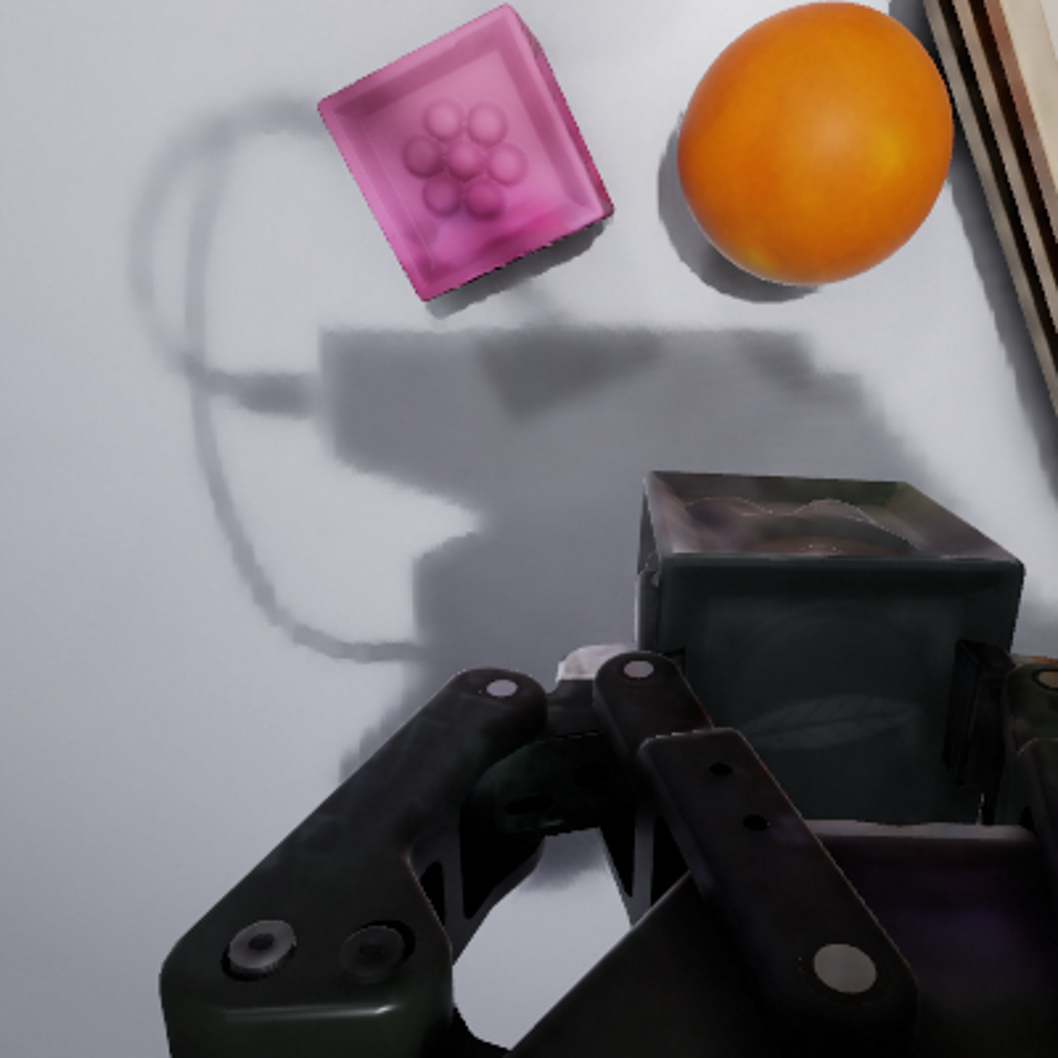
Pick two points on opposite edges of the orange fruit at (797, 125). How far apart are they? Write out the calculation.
Actual size ≈ 6.6 cm
Endpoints: (722, 50), (909, 237)
Size in pixels = √((909 − 722)² + (237 − 50)²) = 264 px
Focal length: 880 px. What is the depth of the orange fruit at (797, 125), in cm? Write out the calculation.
Depth = focal length × actual size / size in pixels = 880 × 6.6 / 264 = 22.0 cm
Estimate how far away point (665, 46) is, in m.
0.262
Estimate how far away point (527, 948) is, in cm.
39.0
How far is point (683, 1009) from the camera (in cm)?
7.3
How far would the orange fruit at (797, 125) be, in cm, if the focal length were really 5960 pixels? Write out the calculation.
Depth = focal length × actual size / size in pixels = 5960 × 6.6 / 264 = 149.0 cm
